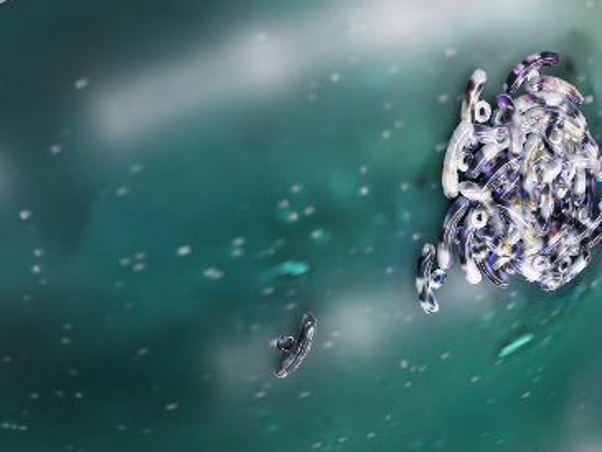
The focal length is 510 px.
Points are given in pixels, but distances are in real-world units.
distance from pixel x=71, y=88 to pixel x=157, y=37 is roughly 2.8 centimeters
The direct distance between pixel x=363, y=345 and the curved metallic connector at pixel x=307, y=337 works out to 2.3 centimeters.
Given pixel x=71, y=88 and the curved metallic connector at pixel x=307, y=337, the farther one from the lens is the curved metallic connector at pixel x=307, y=337.
